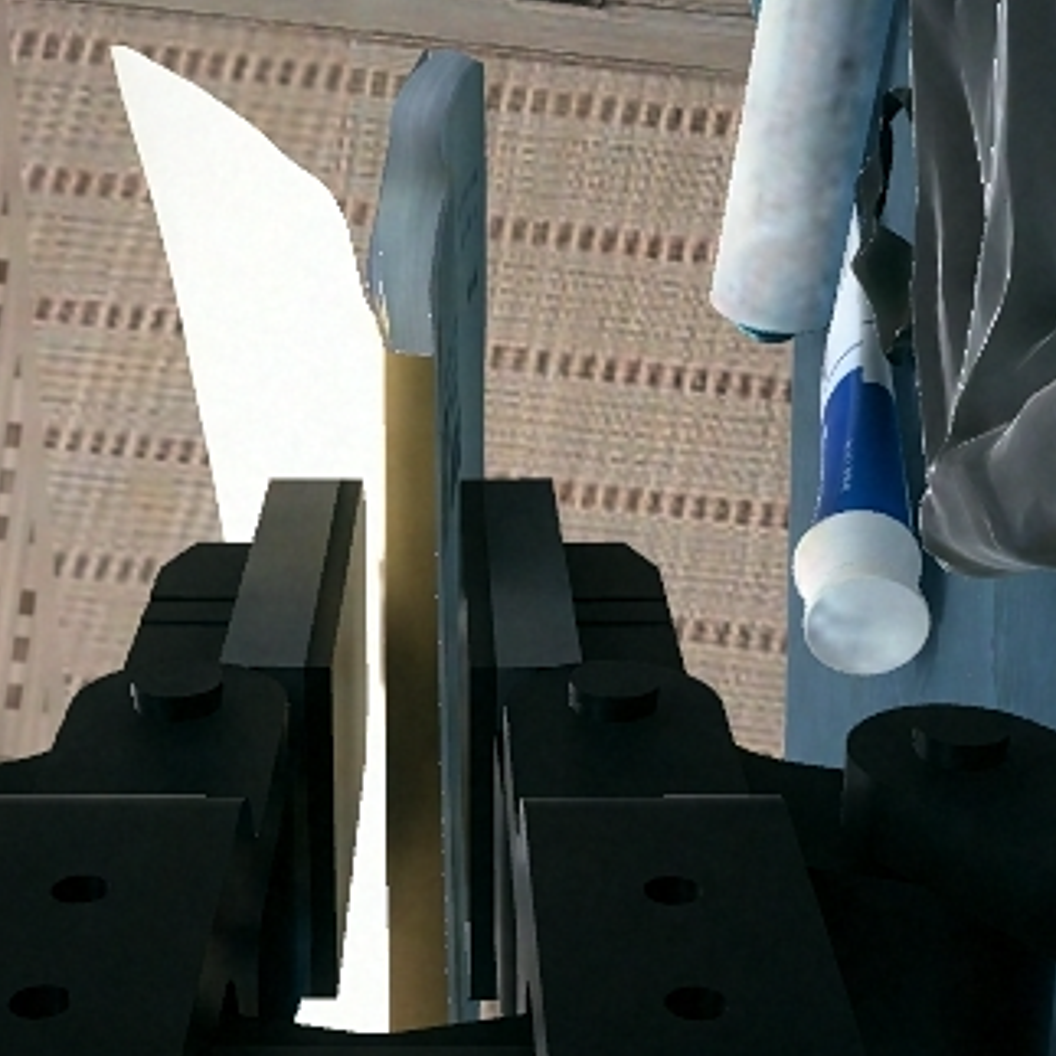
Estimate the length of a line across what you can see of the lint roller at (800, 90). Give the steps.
True span ~ 4.4 cm
Edge pixels: (749, 80), (872, 105)
Span in pixels = sqrt((872 - 749)**2 + (105 - 80)**2) = 126 px
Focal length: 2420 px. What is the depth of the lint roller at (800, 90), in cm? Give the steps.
Distance = focal length * true span / span in pixels = 2420 * 4.4 / 126 = 84.5 cm
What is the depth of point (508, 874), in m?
0.13
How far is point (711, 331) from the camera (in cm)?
109.4
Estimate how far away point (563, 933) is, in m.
0.10
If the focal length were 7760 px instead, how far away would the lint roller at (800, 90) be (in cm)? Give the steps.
Distance = focal length * true span / span in pixels = 7760 * 4.4 / 126 = 271.0 cm
